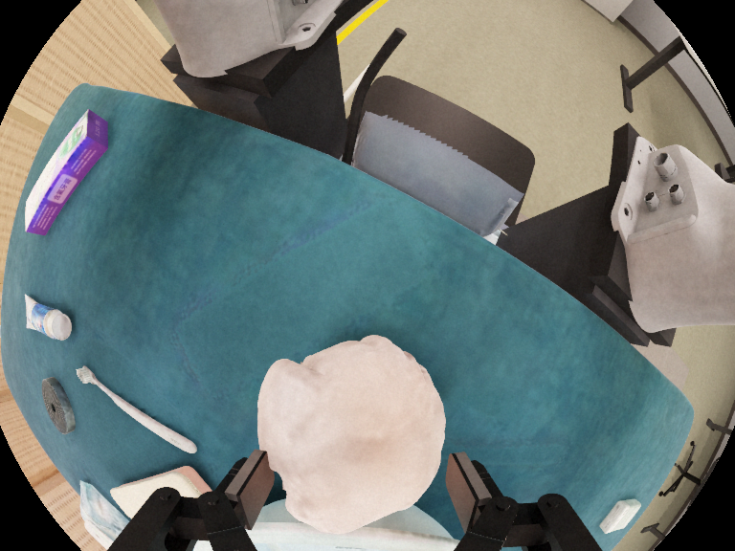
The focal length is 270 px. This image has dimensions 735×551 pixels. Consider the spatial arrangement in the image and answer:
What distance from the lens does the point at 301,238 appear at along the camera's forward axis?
19.4 centimetres

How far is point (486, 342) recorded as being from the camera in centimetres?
19.1

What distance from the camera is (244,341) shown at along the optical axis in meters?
0.19

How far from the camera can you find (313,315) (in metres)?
0.19

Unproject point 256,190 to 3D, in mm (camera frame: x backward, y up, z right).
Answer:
(-195, 66, -86)

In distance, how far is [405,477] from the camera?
10.4 cm

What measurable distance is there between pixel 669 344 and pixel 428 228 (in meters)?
0.32

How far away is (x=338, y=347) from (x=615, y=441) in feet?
1.17

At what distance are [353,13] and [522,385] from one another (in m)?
0.41

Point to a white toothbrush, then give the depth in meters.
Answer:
[127,407], 0.179 meters

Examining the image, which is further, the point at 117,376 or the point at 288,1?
the point at 117,376

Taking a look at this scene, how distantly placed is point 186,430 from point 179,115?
309mm

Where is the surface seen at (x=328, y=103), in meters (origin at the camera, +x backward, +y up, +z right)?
(-0.332, 0.243, -0.055)

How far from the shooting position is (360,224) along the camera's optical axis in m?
0.19

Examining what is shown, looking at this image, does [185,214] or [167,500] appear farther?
[185,214]

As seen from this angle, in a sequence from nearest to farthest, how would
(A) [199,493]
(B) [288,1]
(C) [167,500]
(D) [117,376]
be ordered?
(C) [167,500]
(B) [288,1]
(A) [199,493]
(D) [117,376]

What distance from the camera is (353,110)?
0.33 meters

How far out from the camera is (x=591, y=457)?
18.6 centimetres
